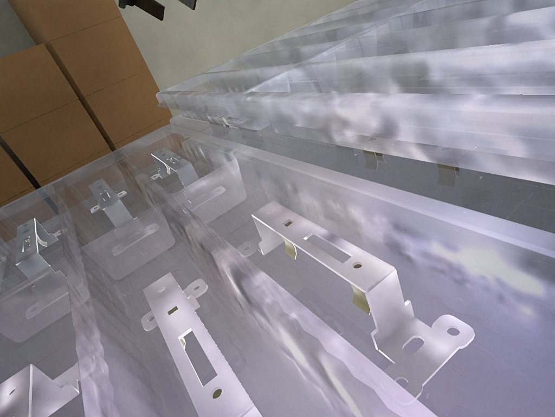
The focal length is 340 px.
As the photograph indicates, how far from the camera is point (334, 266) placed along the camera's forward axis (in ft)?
0.342

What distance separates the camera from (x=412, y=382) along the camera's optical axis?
3.57 inches

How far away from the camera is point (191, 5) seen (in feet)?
2.112

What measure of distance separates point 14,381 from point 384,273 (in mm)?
119

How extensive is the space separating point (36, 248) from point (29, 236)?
28mm

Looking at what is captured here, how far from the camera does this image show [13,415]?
0.097 metres

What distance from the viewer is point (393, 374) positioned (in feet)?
0.308

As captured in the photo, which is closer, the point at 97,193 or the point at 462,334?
the point at 462,334

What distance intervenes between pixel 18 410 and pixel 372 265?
10.9 centimetres

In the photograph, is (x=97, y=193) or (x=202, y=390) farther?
(x=97, y=193)

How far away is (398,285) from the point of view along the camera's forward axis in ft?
0.323

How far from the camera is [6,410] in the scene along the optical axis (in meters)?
0.100

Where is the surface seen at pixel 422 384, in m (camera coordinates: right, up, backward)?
(0.038, -0.046, -0.090)

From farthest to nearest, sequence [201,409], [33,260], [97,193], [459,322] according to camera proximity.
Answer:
[97,193], [33,260], [459,322], [201,409]

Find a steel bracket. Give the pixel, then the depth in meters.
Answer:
(386, 293), 0.097 meters

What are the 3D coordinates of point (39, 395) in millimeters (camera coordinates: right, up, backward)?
(-81, -64, -117)

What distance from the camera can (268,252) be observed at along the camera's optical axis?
0.519 feet

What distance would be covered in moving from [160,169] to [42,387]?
19.4 centimetres
